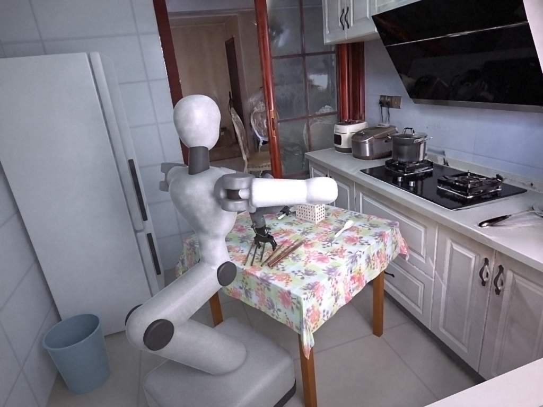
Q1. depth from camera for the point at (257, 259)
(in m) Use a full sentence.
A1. From the look of it, the point at (257, 259) is 1.57 m from the camera.

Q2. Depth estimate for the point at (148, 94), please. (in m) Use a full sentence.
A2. Along the camera's viewing axis, the point at (148, 94) is 2.54 m out.

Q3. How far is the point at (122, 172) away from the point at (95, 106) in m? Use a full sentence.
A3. distance from the point at (122, 172) to the point at (95, 106) is roughly 0.38 m

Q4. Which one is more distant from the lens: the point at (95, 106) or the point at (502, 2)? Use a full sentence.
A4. Seen from the camera, of the point at (95, 106) and the point at (502, 2) the further one is the point at (95, 106).

